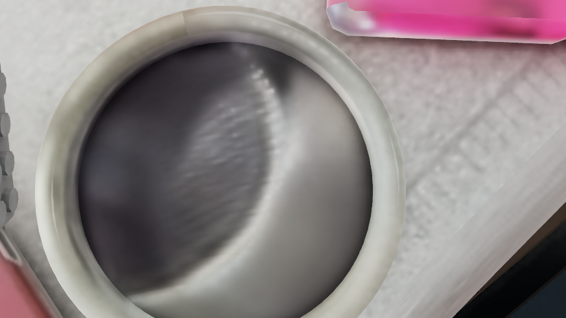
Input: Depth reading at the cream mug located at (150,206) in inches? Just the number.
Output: 5.2
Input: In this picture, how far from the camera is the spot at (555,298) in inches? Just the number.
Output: 26.9
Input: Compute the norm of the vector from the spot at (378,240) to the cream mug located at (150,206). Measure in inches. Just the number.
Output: 1.6
